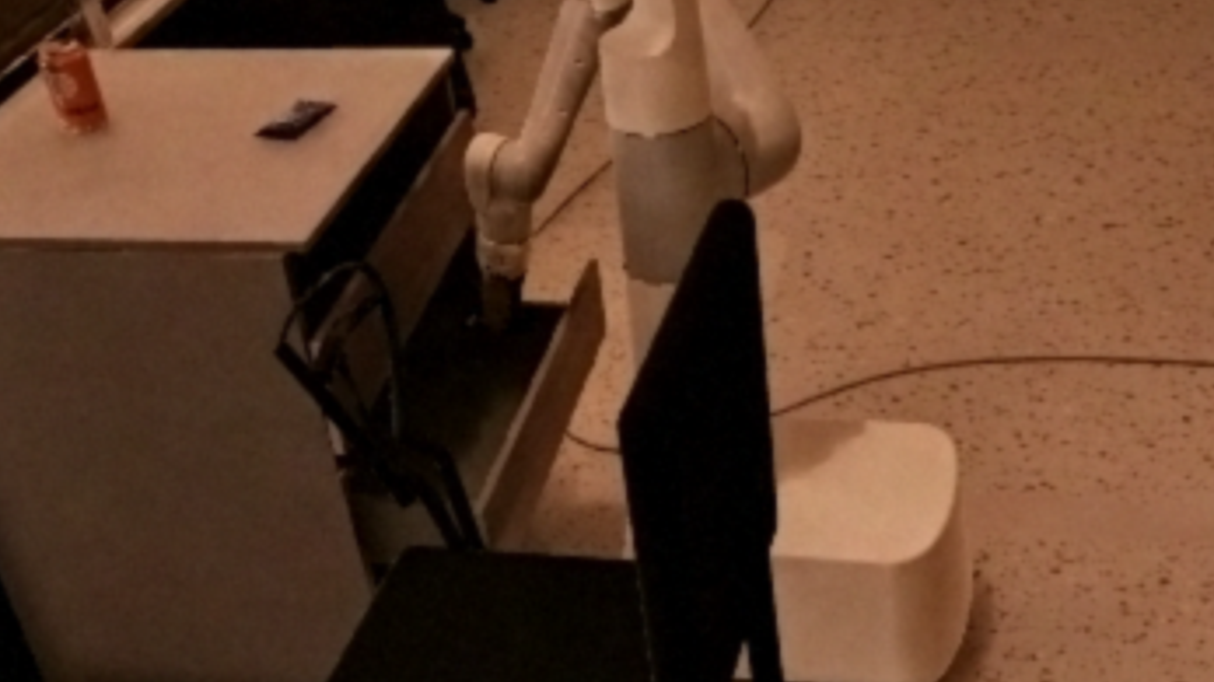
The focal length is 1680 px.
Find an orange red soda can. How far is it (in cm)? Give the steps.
Location: (85, 106)
Edges: (56, 38), (87, 132)
Size in the image = √((87 - 56)² + (132 - 38)²) = 99 px
Actual size ≈ 13.1 cm
Distance from the camera = focal length · actual size / size in the image = 1680 · 13.1 / 99 = 222.3 cm
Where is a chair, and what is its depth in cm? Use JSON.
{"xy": [540, 680], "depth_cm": 191.0}
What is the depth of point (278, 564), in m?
2.353
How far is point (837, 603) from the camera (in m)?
2.412
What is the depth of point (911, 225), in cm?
374.7
